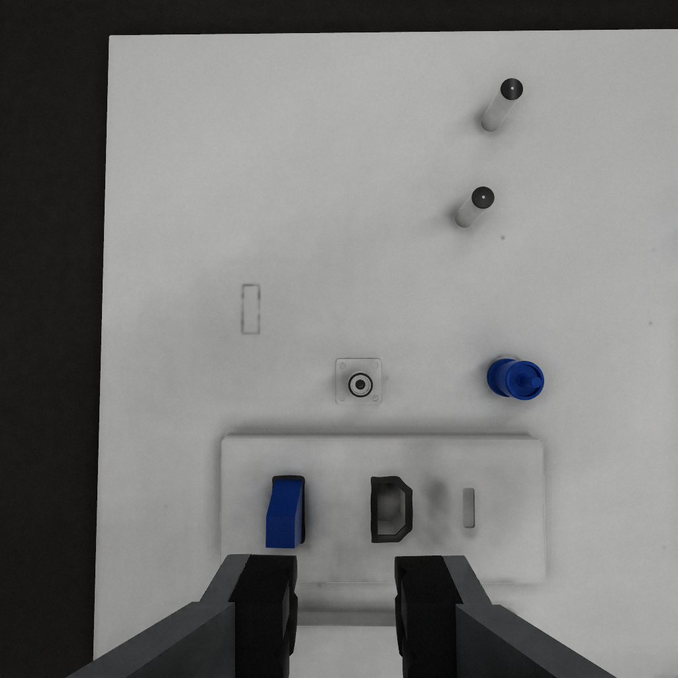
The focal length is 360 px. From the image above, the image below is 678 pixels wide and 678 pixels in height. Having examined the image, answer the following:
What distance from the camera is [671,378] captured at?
0.457 ft

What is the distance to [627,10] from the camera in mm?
154

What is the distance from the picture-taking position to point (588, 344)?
14.0 centimetres

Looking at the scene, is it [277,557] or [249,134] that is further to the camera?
[249,134]

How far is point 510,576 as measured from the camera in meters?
0.128

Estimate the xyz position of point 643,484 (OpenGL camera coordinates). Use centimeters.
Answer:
(11.6, -5.5, -13.8)

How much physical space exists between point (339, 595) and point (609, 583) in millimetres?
101

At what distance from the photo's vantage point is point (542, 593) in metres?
0.137

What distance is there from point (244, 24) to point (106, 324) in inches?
5.47

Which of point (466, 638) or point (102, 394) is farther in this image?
point (102, 394)

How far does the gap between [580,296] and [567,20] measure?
0.120m

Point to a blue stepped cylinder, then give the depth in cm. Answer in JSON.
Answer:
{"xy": [523, 381], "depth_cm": 12.3}

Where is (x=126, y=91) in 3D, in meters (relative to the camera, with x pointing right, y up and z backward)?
(-0.085, 0.100, -0.146)

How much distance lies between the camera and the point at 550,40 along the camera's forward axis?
0.145 m

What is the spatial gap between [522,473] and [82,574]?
0.579 feet

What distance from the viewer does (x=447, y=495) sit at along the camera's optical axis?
0.426 feet

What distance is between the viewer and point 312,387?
14.1 centimetres

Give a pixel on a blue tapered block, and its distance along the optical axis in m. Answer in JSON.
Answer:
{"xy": [288, 523], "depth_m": 0.113}
